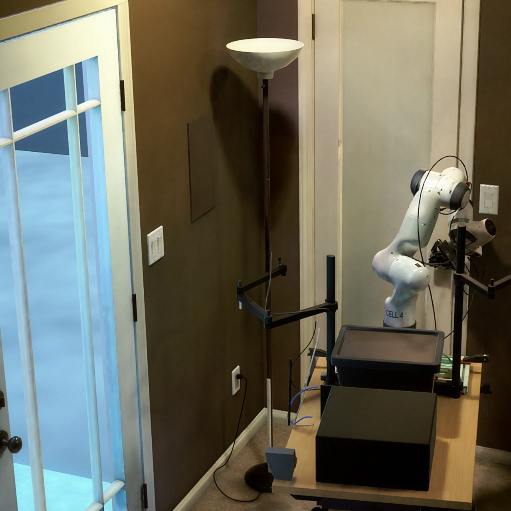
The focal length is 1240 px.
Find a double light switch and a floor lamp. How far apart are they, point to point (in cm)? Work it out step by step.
Double light switch: pixel (157, 230), depth ≈ 440.4 cm
Floor lamp: pixel (267, 55), depth ≈ 441.1 cm
Offset across the image ≈ 73.6 cm
Depth offset = 441.1 − 440.4 = 0.7 cm
Distance = √(offset across the image² + depth offset²) = √(73.6² + 0.7²) = 73.6 cm
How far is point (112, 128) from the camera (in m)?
4.02
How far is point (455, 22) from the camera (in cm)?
470.0
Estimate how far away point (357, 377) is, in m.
4.09
